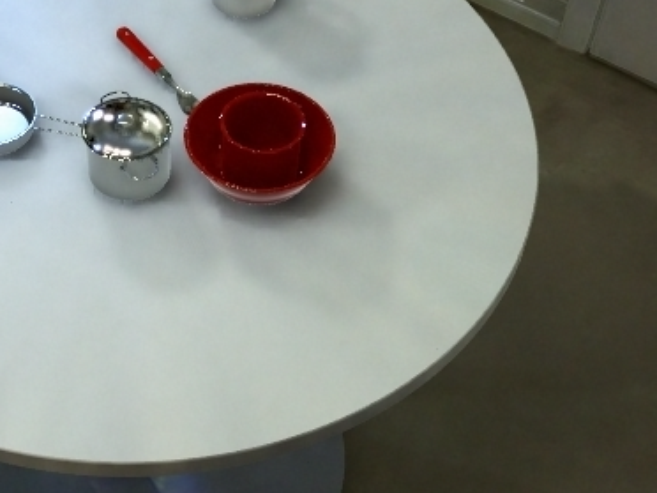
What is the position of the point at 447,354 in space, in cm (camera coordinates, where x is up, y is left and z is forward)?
(-10.8, -11.9, 135.0)

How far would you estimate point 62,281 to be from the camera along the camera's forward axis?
136.4 cm

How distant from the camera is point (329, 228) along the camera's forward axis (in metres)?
1.441

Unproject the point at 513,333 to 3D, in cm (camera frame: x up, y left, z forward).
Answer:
(-14.8, -31.4, 230.2)

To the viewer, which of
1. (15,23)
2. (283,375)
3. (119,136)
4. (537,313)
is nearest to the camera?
(283,375)

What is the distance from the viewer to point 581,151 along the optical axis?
2601mm

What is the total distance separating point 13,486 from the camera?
6.565ft

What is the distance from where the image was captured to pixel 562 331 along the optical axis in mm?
2314

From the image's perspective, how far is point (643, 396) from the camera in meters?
2.240

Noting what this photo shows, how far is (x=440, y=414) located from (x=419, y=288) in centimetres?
82.0

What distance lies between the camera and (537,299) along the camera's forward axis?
2355mm

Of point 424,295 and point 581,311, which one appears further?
point 581,311

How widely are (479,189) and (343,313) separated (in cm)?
23.7

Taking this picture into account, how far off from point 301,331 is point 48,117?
38.6 centimetres

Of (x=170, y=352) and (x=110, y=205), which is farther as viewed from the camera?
(x=110, y=205)

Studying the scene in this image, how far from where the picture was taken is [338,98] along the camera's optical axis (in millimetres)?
1572

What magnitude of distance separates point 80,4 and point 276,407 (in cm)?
62.8

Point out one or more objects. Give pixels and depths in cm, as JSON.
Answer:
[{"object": "silver lid", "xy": [143, 133], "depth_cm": 140.6}]
